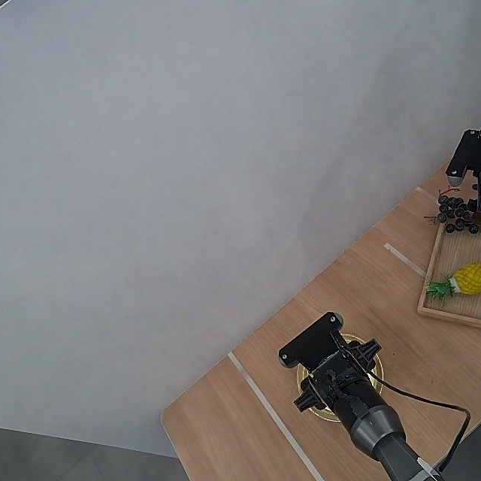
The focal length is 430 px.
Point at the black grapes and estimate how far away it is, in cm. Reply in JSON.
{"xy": [458, 207], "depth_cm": 92.6}
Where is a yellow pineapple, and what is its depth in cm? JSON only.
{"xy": [470, 282], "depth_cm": 85.0}
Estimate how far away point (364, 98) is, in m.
0.79
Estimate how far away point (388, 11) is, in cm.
70.0
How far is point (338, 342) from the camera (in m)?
0.66
